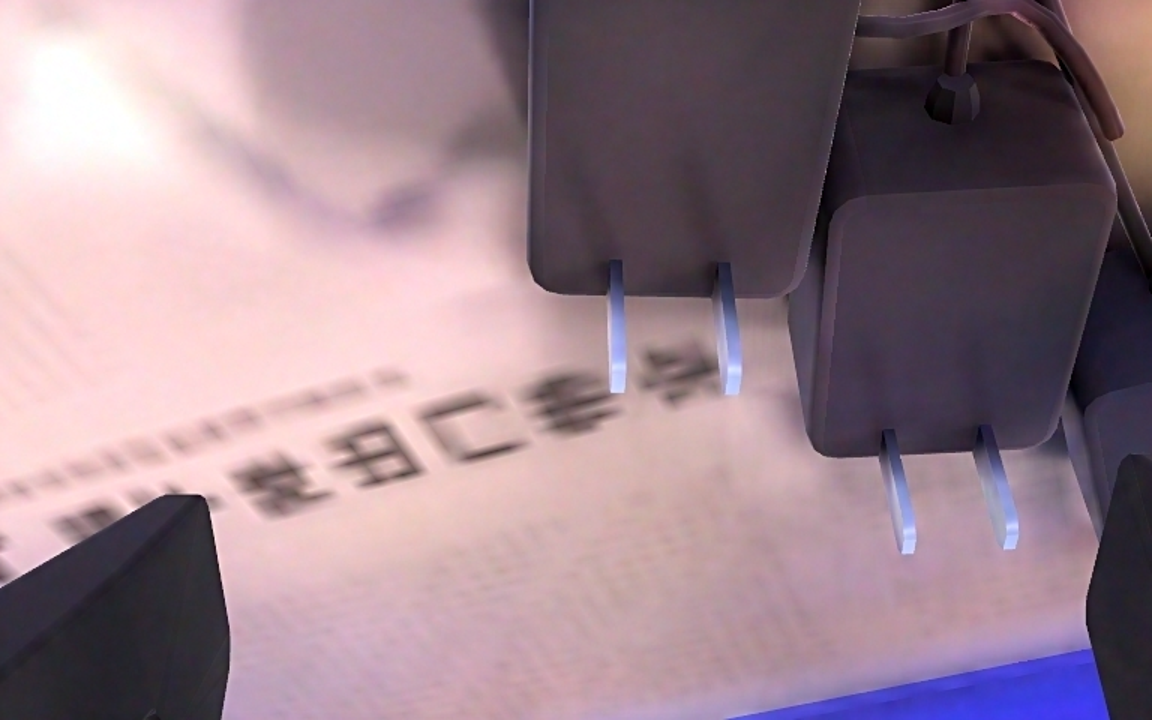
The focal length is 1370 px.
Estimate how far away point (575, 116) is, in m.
0.147
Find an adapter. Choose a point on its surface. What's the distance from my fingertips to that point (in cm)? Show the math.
Where the fingertips would meet: at (657, 550), depth: about 9.4 cm
Adapter: at (639, 96), depth: about 14.5 cm
Ahead = object depth - fingertip depth = 14.5 - 9.4 = 5.1 cm
Right of the fingertips: about 0.1 cm
Down from the fingertips: about -4.1 cm
Straight-line distance = sqrt(ahead^2 + right^2 + down^2) = sqrt(5.1^2 + 0.1^2 + (-4.1)^2) = 6.5 cm
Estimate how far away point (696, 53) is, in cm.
14.1
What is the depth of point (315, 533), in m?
0.242
